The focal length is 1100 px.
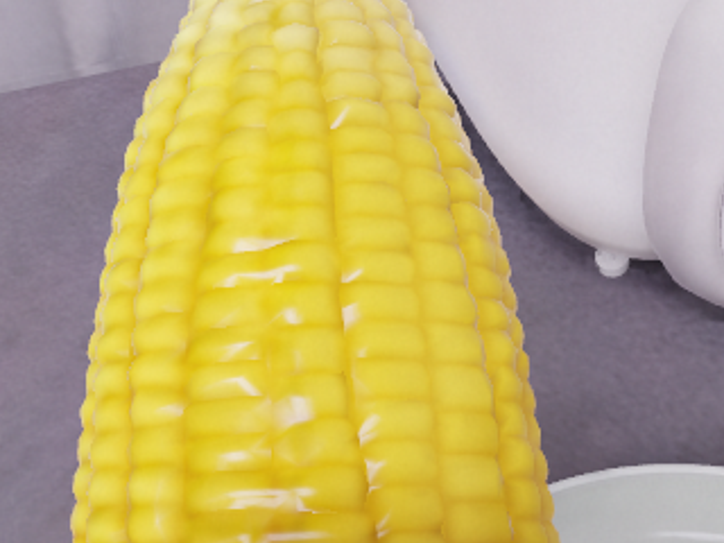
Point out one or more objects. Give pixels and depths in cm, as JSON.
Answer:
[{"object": "yellow corn", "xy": [263, 306], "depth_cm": 10.4}]

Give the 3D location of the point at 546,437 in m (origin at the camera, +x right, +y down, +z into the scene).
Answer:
(0.058, 0.053, 0.351)

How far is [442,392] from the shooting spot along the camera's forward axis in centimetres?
10.5

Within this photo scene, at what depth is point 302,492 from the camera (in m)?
0.096

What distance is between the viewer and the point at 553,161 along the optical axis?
0.356 meters

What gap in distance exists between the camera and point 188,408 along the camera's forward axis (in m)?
0.102

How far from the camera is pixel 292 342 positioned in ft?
0.333

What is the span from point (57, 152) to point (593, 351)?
221 mm

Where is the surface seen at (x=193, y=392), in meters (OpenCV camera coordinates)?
(-0.016, 0.011, 0.102)

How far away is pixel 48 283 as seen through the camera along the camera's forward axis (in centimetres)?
39.0

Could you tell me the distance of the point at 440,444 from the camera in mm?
102

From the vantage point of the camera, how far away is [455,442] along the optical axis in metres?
0.103
